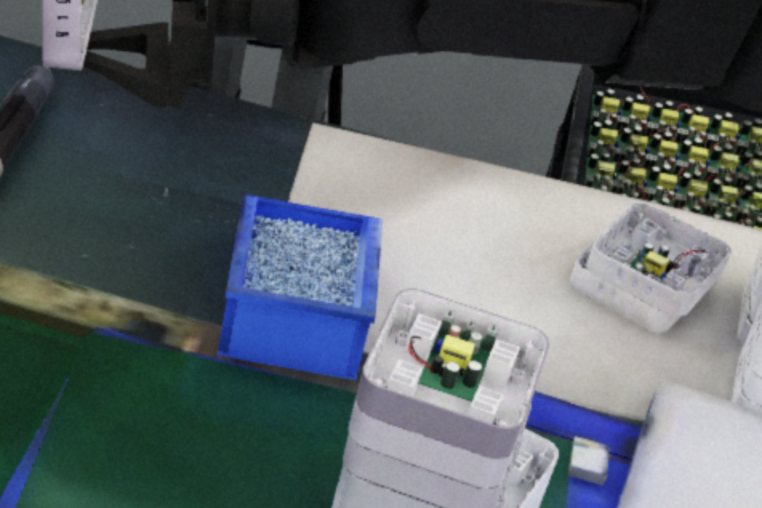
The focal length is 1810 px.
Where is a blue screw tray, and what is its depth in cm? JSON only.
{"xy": [328, 330], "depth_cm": 139.7}
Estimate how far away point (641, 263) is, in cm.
150.4
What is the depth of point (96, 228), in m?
1.539
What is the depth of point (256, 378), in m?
1.412
